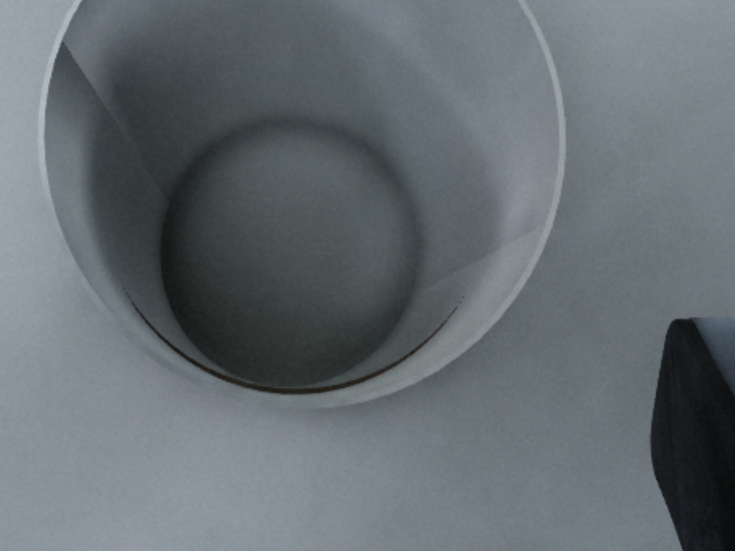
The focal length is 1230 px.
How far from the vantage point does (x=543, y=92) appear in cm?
17.8

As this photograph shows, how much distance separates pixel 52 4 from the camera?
0.870 ft

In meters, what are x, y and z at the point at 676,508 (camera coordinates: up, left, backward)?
(-0.026, -0.034, -0.139)

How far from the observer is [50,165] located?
0.174 meters

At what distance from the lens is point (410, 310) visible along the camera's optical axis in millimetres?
249

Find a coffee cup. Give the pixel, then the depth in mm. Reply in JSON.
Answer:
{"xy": [363, 71], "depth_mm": 231}

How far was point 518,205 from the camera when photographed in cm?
19.0

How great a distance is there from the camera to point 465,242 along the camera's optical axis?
8.63 inches

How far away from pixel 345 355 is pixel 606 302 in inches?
2.21

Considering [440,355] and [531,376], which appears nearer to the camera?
[440,355]

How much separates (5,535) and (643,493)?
0.428ft

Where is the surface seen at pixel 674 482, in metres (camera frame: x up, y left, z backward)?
(-0.023, -0.034, -0.140)

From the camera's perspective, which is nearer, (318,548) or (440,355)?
(440,355)

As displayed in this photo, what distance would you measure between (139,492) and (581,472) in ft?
0.297

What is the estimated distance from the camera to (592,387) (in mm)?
259

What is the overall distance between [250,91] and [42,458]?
3.42 inches

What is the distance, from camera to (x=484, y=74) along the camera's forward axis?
19.7 cm

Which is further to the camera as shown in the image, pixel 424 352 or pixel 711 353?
pixel 424 352
